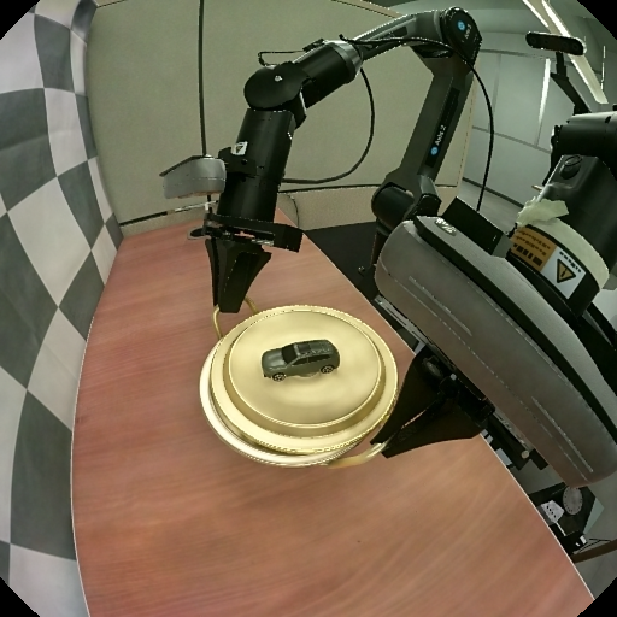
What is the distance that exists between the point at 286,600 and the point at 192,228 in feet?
2.34

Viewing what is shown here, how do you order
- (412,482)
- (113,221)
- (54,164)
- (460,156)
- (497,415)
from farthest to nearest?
(460,156) → (113,221) → (54,164) → (412,482) → (497,415)

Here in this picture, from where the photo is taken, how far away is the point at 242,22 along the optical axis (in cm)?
40.4

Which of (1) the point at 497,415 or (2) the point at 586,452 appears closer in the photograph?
(2) the point at 586,452

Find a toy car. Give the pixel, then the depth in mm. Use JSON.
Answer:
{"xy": [316, 352], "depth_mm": 229}

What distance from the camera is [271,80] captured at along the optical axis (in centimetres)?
21.1

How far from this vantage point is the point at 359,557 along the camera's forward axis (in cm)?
17.0

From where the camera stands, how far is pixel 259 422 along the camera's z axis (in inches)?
7.67

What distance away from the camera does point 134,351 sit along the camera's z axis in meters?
0.34

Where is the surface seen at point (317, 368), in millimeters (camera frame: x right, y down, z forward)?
(8, 50, 232)

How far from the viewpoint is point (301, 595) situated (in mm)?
142

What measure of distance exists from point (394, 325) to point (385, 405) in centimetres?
126.4

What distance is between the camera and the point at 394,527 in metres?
0.19

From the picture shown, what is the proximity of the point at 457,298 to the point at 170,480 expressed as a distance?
282 mm

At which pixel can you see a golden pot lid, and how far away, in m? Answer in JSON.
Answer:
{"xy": [246, 403], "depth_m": 0.202}

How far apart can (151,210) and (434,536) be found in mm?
819

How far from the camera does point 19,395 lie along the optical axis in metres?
0.17

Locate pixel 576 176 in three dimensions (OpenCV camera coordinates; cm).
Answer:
(12.6, -6.2, 7.9)

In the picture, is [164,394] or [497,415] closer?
[497,415]
